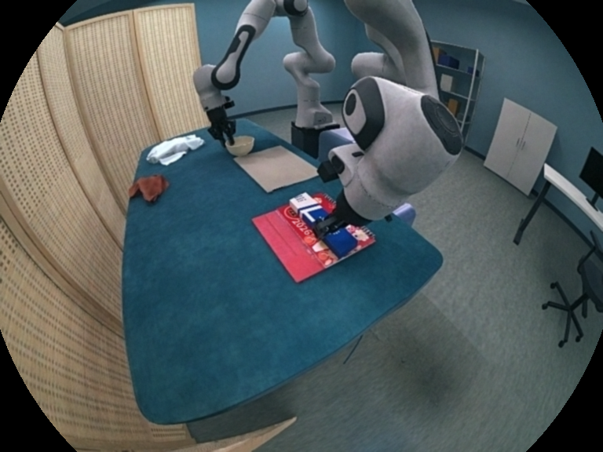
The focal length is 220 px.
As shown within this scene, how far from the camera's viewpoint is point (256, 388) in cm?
26.4

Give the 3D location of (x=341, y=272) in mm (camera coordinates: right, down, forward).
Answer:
(79, 93, 425)

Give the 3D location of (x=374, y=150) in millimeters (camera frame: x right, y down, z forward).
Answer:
(87, -90, 242)

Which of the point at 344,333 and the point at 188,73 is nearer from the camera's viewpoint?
the point at 344,333

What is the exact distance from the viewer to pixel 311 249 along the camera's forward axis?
46.1 centimetres

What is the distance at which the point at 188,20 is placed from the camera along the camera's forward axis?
3.194 ft

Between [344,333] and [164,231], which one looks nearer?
[344,333]

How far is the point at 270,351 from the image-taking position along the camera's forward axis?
31.0 centimetres

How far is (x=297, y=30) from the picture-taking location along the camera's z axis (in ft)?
2.191

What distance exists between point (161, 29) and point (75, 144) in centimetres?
101.3

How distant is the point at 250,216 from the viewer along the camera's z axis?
55.4 centimetres

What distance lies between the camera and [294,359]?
0.301 meters

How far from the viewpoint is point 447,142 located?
17.0 centimetres

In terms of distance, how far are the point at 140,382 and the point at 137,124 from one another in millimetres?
1593

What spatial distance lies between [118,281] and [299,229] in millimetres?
911

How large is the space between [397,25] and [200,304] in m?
0.595

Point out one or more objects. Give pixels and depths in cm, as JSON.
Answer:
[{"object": "reddish-brown cloth", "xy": [155, 186], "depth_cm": 63.6}, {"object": "cream bowl", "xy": [239, 142], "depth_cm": 85.8}, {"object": "white cloth", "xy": [166, 158], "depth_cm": 85.2}, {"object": "red spiral-bound calendar", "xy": [283, 233], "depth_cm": 50.1}, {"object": "placemat", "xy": [270, 168], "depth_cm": 73.3}]
